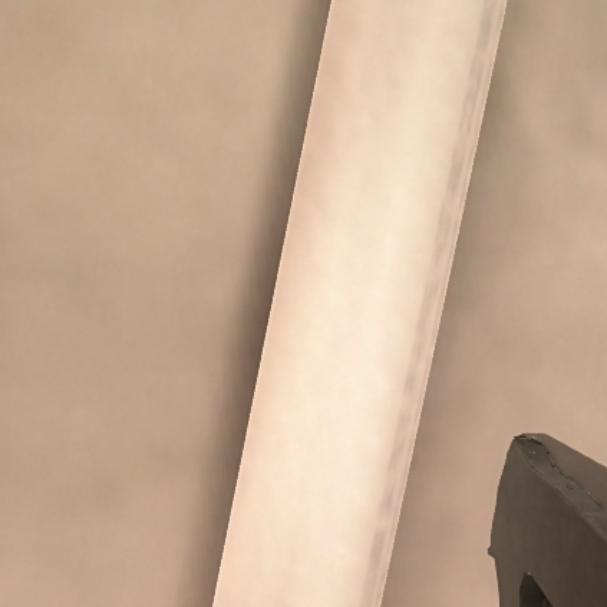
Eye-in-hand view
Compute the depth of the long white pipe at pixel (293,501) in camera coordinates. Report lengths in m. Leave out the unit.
0.134
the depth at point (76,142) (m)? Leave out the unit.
0.152
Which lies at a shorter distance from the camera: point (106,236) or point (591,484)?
point (591,484)
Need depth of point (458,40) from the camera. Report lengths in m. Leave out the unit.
0.134
